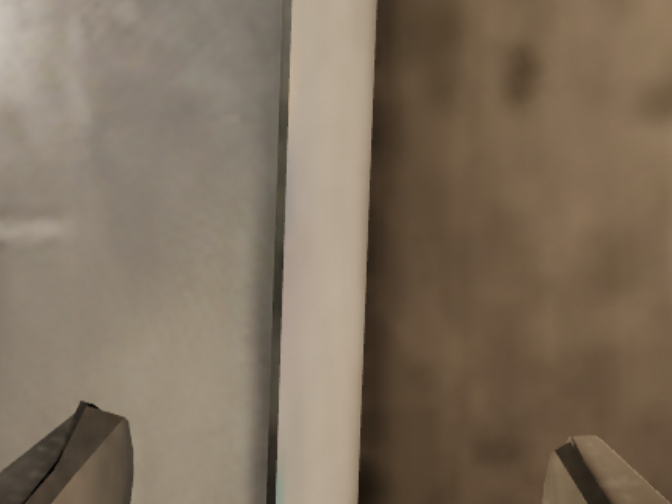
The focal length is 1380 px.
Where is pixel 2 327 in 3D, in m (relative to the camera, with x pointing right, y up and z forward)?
(-0.053, -0.012, 0.218)

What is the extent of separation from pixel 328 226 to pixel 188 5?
0.050 m

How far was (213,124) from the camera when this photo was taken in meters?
0.208

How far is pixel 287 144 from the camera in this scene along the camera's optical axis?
154 mm

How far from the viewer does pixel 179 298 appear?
0.211 m

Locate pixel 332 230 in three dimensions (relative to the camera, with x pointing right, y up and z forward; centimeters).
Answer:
(0.0, 0.3, 18.0)

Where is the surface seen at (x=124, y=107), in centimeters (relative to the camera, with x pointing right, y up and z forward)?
(-3.2, 2.2, 21.1)

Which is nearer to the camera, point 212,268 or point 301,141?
point 301,141

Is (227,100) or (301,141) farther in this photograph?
(227,100)

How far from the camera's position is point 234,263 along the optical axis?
0.683 ft

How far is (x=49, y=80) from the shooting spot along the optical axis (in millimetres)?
213

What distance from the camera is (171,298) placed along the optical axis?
0.692 ft

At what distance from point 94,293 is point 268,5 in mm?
52

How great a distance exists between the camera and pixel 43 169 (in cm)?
21.5

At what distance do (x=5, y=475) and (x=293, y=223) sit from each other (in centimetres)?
5.1

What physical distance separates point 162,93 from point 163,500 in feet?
0.205

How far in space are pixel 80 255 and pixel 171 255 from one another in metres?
0.015

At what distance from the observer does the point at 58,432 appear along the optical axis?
133 millimetres

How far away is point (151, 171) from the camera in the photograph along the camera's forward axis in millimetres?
210
